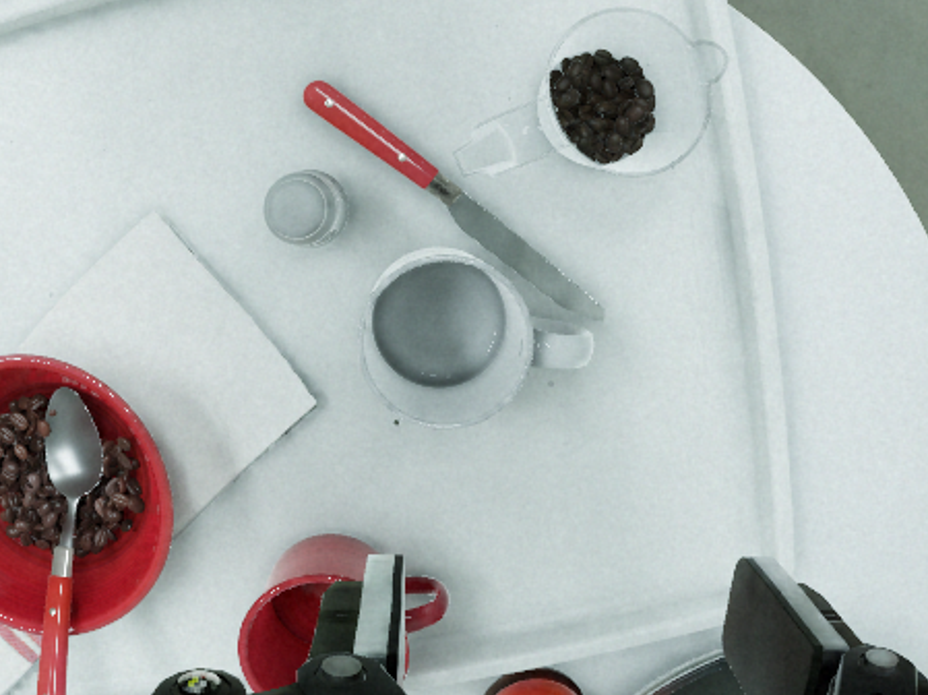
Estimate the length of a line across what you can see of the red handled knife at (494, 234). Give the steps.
Real span ≈ 21.1 cm
Opposite edges: (306, 85), (602, 320)
Span in the image = sqrt((602 - 306)^2 + (320 - 85)^2) = 378 px
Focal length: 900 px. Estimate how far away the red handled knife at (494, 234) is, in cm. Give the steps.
Depth = focal length * real span / span in the image = 900 * 21.1 / 378 = 50.2 cm
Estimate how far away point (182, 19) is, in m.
0.47
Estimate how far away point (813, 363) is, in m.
0.52
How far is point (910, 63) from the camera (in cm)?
117.2
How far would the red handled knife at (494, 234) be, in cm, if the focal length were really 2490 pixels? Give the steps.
Depth = focal length * real span / span in the image = 2490 * 21.1 / 378 = 139.0 cm
